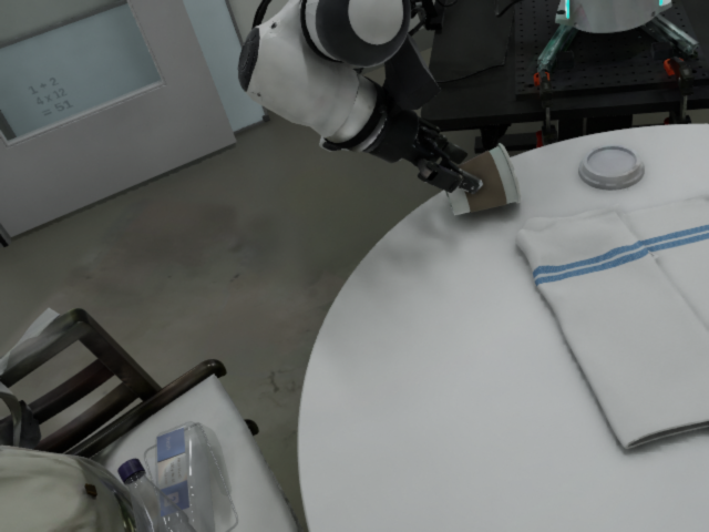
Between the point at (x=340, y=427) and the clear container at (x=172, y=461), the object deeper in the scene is the clear container at (x=172, y=461).
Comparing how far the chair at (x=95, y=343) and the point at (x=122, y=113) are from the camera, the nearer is the chair at (x=95, y=343).
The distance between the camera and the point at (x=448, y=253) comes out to 0.931 m.
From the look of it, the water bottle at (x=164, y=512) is 0.822 m from the camera.
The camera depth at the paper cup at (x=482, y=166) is 0.931 m.
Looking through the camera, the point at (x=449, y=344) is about 0.819 m away.
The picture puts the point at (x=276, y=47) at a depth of 0.767 m.
